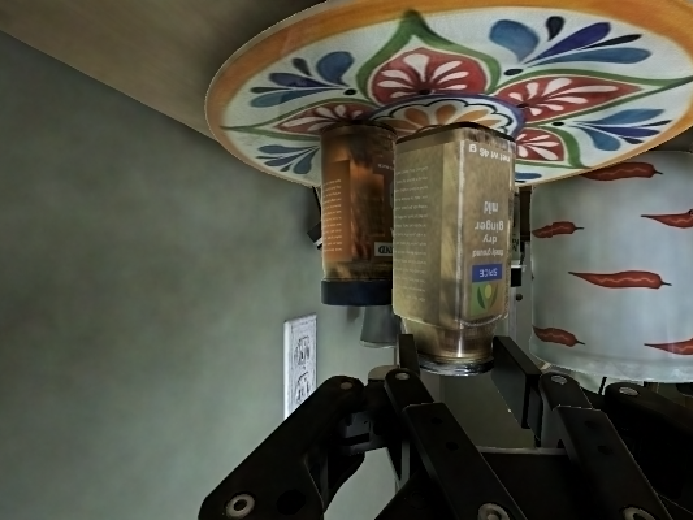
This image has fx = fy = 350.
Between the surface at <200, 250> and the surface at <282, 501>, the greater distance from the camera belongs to the surface at <200, 250>.
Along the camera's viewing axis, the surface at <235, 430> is 28.4 cm out.
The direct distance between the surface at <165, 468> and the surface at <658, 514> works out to 24.6 cm.
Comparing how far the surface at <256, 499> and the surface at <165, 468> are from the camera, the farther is the surface at <165, 468>.
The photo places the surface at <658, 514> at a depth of 5.8 cm.
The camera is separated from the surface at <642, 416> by 9.5 cm.
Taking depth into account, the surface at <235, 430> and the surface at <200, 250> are 14.6 cm apart.
